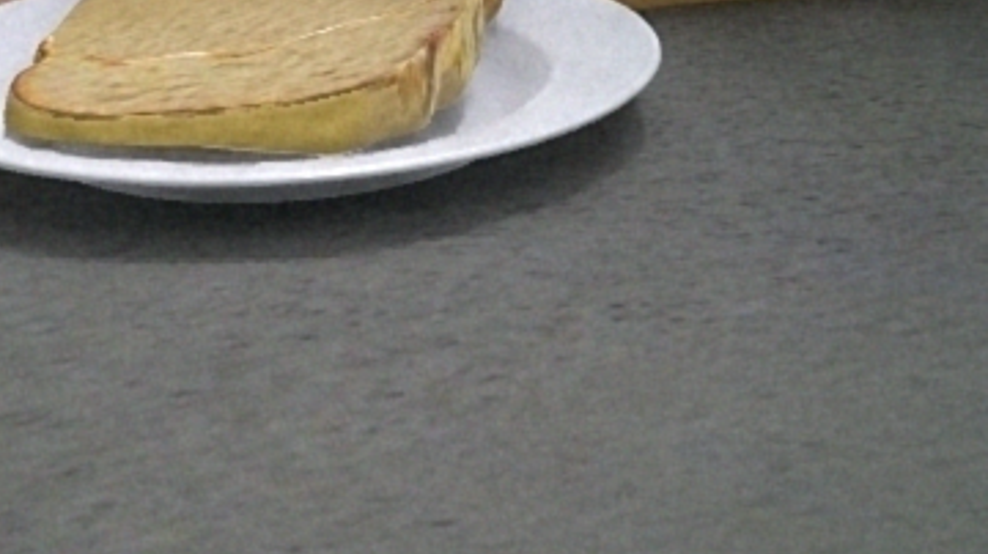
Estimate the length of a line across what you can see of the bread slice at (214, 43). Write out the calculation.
Real size ≈ 11.5 cm
Edge pixels: (38, 47), (482, 37)
Apparent size = √((482 - 38)² + (47 - 37)²) = 444 px
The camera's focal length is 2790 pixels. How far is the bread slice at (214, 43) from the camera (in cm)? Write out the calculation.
Distance from the camera = focal length · real size / apparent size = 2790 · 11.5 / 444 = 72.3 cm
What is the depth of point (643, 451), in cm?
52.8
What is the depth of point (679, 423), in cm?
54.0
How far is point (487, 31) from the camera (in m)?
0.775
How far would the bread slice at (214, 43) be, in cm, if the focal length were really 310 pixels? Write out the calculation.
Distance from the camera = focal length · real size / apparent size = 310 · 11.5 / 444 = 8.0 cm
